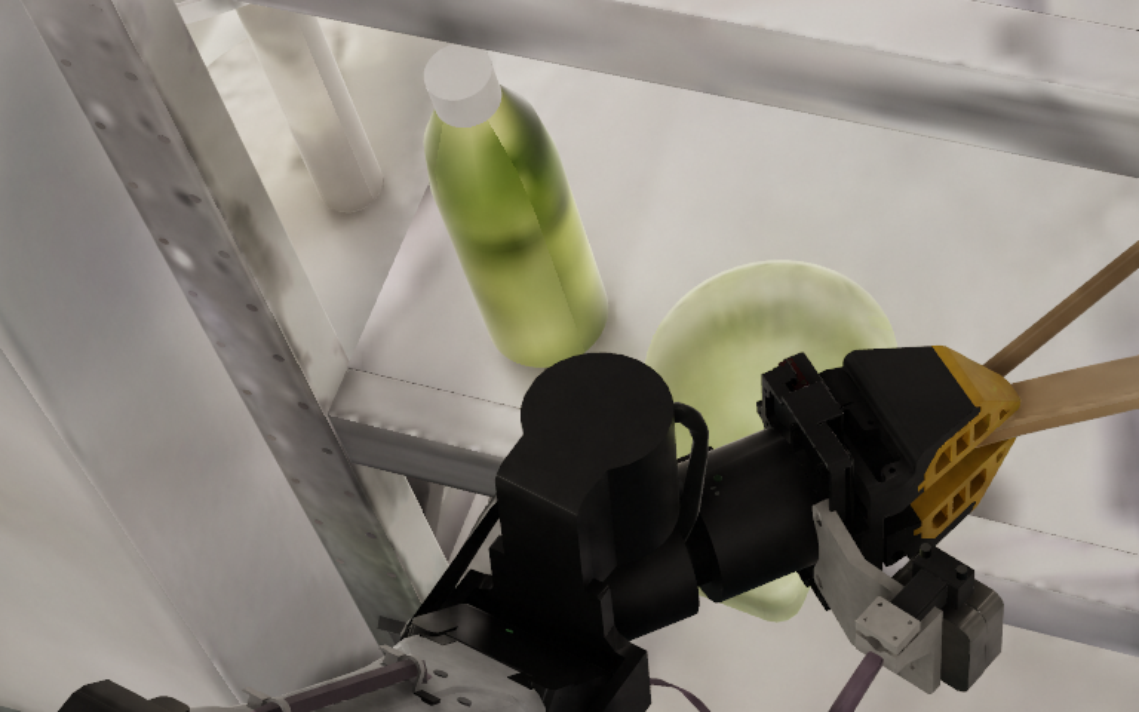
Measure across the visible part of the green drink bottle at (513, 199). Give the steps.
Actual span ≈ 6.3 cm
Edges: (446, 226), (567, 179)
Span in pixels = √((567 − 446)² + (226 − 179)²) = 130 px
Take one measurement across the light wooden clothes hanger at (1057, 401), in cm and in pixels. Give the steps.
Actual span ≈ 2.2 cm
Edges: (1050, 374), (1063, 425)
Span in pixels = √((1063 − 1050)² + (425 − 374)²) = 53 px
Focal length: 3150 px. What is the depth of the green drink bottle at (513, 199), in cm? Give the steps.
Depth = focal length × actual span ÷ span in pixels = 3150 × 6.3 ÷ 130 = 152.7 cm
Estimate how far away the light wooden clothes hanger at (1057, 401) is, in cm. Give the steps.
Depth = focal length × actual span ÷ span in pixels = 3150 × 2.2 ÷ 53 = 130.8 cm
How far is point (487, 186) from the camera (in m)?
1.473
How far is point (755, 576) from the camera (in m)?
1.227
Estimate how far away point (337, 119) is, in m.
2.258
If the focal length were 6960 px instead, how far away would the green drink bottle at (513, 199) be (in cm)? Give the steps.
Depth = focal length × actual span ÷ span in pixels = 6960 × 6.3 ÷ 130 = 337.3 cm
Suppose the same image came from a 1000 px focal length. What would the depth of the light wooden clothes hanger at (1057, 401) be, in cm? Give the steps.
Depth = focal length × actual span ÷ span in pixels = 1000 × 2.2 ÷ 53 = 41.5 cm
